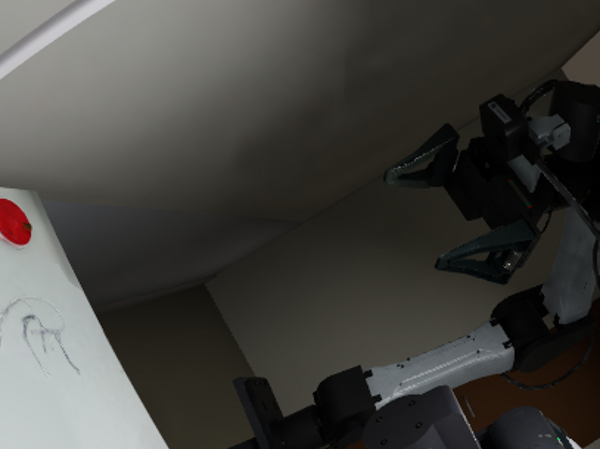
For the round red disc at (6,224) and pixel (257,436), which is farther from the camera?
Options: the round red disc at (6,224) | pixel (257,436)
pixel (257,436)
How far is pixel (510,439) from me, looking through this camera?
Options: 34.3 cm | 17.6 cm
34.3 cm
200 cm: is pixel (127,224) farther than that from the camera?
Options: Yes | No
No
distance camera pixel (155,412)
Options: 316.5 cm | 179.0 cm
179.0 cm
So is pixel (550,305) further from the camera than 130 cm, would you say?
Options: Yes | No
No
